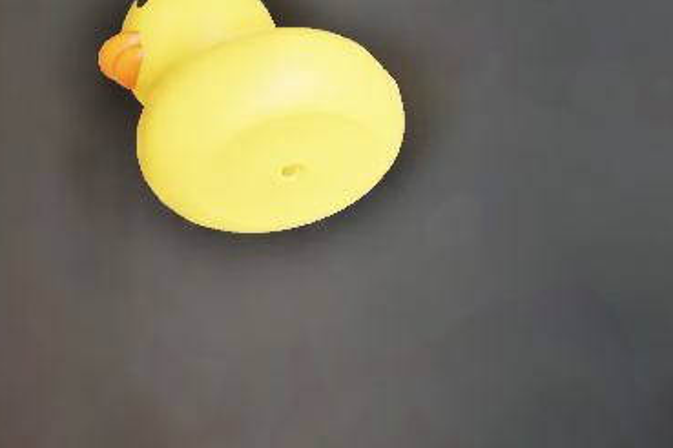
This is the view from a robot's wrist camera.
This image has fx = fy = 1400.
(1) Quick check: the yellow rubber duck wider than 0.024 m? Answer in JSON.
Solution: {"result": true}
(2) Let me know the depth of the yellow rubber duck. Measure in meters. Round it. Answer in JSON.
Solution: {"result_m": 0.24}
